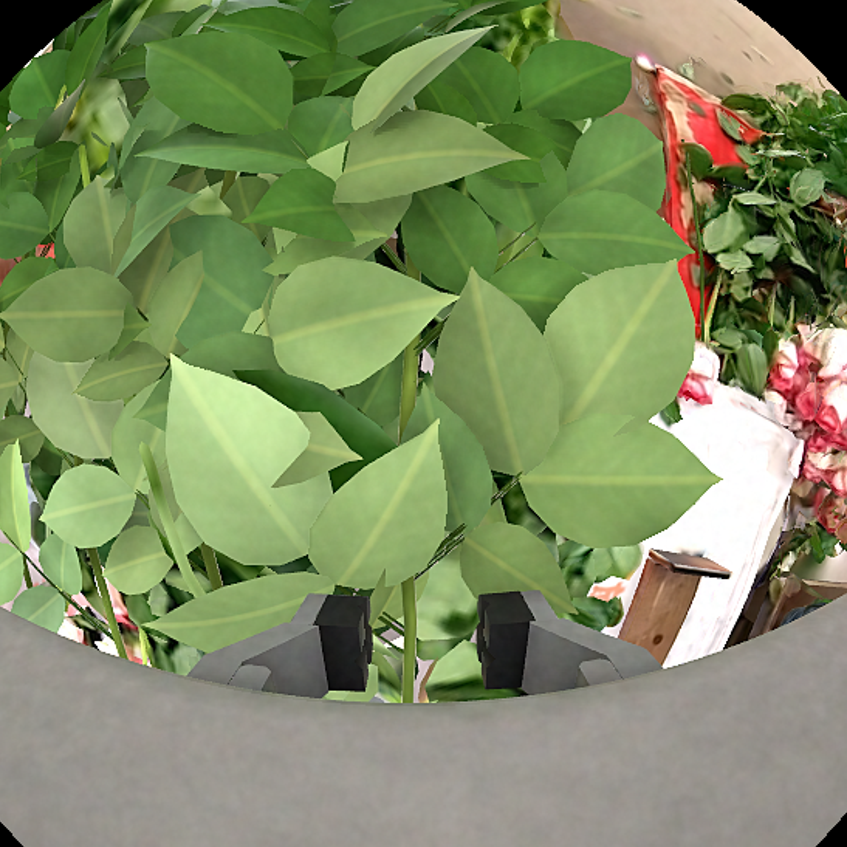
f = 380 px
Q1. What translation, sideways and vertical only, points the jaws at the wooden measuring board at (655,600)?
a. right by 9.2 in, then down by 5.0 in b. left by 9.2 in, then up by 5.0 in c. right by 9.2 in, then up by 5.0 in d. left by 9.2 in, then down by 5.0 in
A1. a

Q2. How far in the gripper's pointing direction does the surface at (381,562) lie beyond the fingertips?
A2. 0.2 in

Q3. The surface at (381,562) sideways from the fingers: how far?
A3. left by 0.4 in

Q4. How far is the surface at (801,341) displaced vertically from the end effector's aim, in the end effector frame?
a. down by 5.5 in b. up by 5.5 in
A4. b

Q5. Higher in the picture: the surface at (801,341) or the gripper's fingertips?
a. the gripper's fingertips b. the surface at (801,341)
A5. b

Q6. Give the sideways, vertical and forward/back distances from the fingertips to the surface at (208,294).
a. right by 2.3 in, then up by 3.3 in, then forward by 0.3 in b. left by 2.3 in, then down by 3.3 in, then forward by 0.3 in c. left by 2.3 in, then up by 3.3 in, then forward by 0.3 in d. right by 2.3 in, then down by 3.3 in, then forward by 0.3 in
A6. c

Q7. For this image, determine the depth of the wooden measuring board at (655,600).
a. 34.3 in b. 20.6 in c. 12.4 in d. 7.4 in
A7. c

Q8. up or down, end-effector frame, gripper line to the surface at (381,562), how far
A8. up by 0.5 in

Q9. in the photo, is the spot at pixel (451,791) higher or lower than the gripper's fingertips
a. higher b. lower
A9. b

